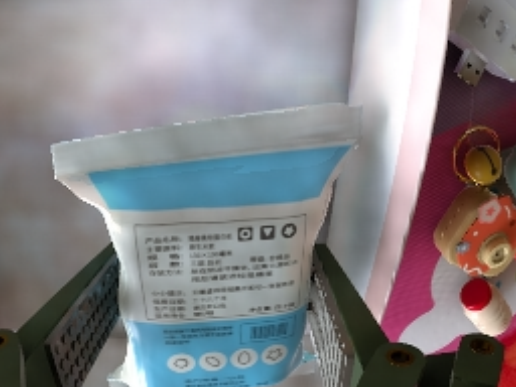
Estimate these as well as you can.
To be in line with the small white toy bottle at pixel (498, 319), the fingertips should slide 0.17 m to the right.
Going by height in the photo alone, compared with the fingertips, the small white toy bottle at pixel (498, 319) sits lower.
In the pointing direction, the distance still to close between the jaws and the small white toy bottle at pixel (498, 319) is 0.04 m.
